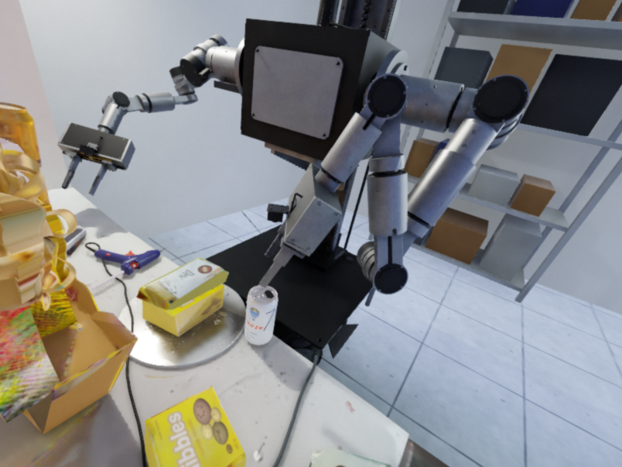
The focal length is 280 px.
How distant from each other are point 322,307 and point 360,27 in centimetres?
74.6

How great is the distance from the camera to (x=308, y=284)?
0.911 m

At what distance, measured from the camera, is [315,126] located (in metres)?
0.602

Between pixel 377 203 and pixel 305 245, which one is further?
pixel 377 203

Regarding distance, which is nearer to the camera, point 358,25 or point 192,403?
point 192,403

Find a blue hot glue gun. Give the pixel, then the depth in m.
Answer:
(131,262), 0.660 m

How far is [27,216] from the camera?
0.213m

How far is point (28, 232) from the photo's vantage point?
21.0 cm

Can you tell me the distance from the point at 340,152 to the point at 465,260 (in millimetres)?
1810

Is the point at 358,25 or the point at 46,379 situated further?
the point at 358,25

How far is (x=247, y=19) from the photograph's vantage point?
61.9cm

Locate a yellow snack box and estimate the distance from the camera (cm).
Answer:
(210, 466), 30.6 cm

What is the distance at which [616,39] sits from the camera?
54.88 inches

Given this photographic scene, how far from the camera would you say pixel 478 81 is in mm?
1670

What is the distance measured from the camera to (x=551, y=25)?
1387 mm

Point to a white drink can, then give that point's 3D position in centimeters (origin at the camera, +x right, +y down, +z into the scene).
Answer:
(260, 304), at (-9.1, 13.0, 48.9)

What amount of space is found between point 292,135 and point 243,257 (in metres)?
0.497

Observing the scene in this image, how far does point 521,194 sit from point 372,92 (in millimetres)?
1676

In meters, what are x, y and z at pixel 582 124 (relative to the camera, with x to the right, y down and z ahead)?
(1.339, -0.526, 1.465)

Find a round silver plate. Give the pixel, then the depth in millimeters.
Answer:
(154, 346), 491 millimeters

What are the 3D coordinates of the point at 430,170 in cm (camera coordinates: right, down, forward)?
(19.8, -10.0, 47.8)

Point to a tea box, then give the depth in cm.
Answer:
(200,275), 54.6 cm
